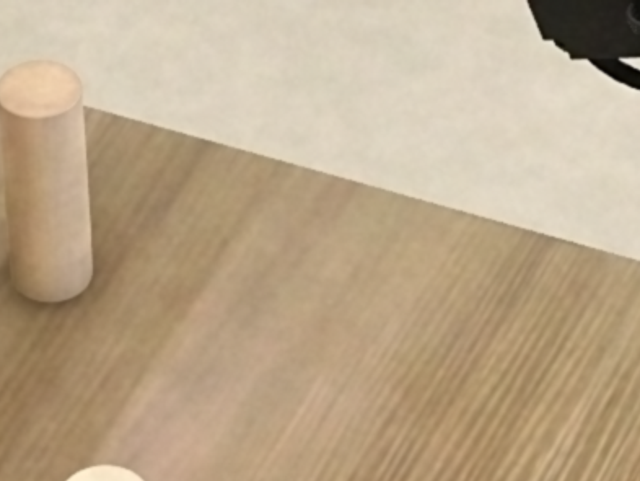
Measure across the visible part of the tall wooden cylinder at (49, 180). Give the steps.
True span ≈ 2.9 cm
Edges: (3, 184), (87, 178)
Span in pixels = sqrt((87 - 3)^2 + (184 - 178)^2) = 84 px
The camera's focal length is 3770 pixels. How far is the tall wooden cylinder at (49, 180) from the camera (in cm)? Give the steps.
Depth = focal length * true span / span in pixels = 3770 * 2.9 / 84 = 130.2 cm
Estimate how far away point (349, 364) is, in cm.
130.5
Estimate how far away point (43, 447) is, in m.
1.285
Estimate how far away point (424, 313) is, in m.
1.320
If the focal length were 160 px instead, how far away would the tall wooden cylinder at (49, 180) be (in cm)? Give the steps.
Depth = focal length * true span / span in pixels = 160 * 2.9 / 84 = 5.5 cm
